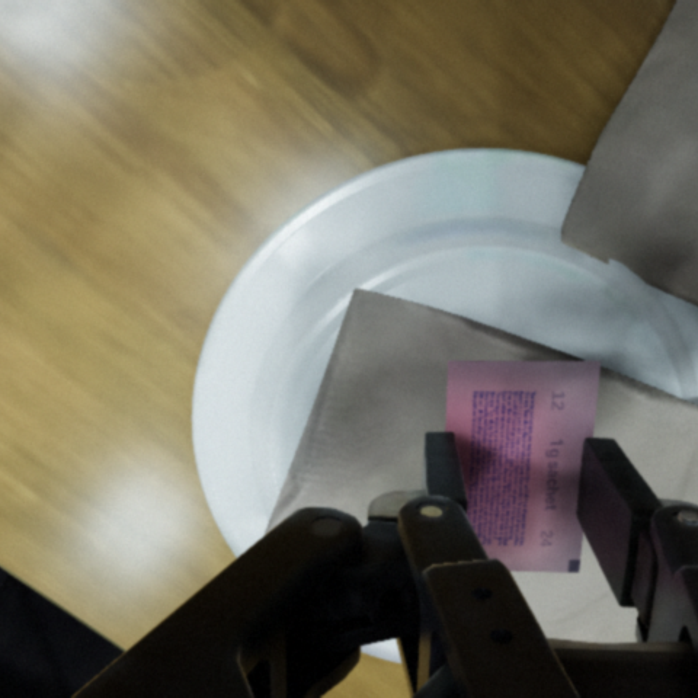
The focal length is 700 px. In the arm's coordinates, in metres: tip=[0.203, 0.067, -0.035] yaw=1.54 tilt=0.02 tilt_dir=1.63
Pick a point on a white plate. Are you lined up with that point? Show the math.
White plate: pixel (471, 224)
Going straight down, the gripper lands at: (486, 395)
Gap right in the image ≈ -0.007 m
Gap up in the image ≈ 0.053 m
Image right, in the arm's axes = (cos(yaw), sin(yaw)) = (cos(1.54), sin(1.54)) = (0.031, 1.000)
Image up, in the arm's axes = (-sin(yaw), cos(yaw)) = (-1.000, 0.031)
Move = gap right · image right + gap up · image up = -0.007 · (0.031, 1.000) + 0.053 · (-1.000, 0.031) = (-0.053, -0.005) m
Goal = tip + move = (0.203, 0.067) + (-0.053, -0.005) = (0.150, 0.062) m
Length of the move = √((-0.053)² + (-0.005)²) = 0.053 m
Lined up (within 0.02 m)? 0.053 ≥ 0.02, so no
